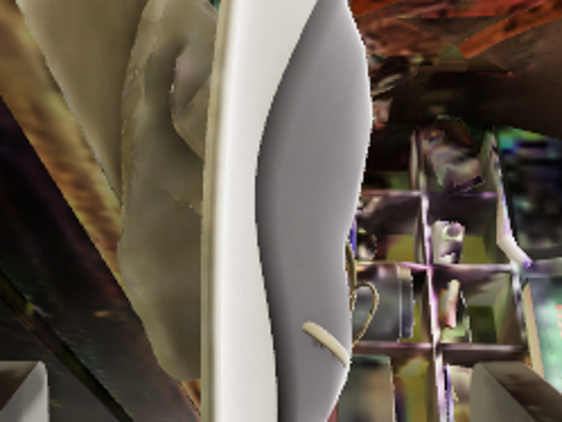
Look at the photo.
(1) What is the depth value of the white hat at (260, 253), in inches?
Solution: 8.6 inches
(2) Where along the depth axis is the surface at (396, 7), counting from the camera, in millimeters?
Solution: 973 millimeters
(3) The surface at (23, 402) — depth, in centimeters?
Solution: 8.0 centimeters
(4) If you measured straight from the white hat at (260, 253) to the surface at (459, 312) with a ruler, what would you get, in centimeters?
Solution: 87.0 centimeters
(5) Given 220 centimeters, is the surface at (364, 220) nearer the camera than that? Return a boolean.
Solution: true
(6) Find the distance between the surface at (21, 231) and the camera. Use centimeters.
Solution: 30.4 centimeters
